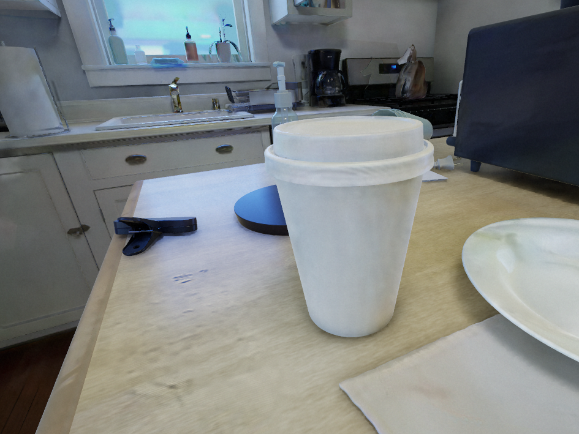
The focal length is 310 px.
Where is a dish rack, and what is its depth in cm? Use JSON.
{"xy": [261, 103], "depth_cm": 166.7}
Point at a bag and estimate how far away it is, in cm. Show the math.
Location: (410, 83)
Edge pixels: (411, 45), (411, 99)
Size in the image = 99 - 45 = 54 px
Actual size ≈ 28.9 cm
Depth = focal length × actual size / size in the image = 310 × 28.9 / 54 = 165.9 cm
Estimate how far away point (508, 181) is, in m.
0.445
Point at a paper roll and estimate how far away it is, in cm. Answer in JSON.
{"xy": [13, 79], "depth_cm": 102.6}
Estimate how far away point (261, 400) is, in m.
0.151
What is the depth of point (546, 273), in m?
0.227
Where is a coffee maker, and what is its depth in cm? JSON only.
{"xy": [322, 101], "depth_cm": 181.6}
